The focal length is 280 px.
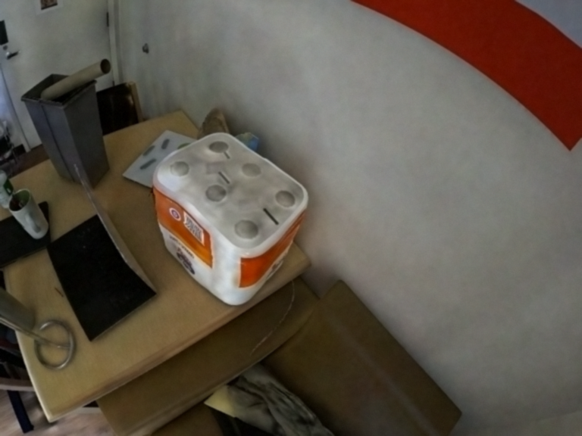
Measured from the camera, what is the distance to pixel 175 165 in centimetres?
57.1

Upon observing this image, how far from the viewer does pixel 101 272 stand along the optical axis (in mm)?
643

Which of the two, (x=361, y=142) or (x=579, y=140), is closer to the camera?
(x=579, y=140)

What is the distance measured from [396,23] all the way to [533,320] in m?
0.569

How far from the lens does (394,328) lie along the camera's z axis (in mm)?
673

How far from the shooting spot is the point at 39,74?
1353 mm

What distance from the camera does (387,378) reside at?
0.618 m

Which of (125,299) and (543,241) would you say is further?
(125,299)

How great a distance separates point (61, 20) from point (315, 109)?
217.9 cm

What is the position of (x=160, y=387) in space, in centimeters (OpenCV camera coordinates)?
(-34.9, 45.3, 60.4)

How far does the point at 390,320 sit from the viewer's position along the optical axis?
67.3 centimetres

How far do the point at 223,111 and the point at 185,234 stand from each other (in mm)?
484

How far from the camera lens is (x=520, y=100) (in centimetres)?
26.9

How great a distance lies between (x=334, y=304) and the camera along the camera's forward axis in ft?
2.339

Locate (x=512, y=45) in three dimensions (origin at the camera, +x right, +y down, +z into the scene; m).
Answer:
(0.293, -0.229, 0.240)

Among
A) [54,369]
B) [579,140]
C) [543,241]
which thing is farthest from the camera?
[54,369]

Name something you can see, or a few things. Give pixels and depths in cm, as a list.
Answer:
- metal paper towel holder (61, 365): 46.7 cm
- tan roll (98, 69): 54.6 cm
- black laptop (84, 269): 63.1 cm

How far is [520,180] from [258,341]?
74.5cm
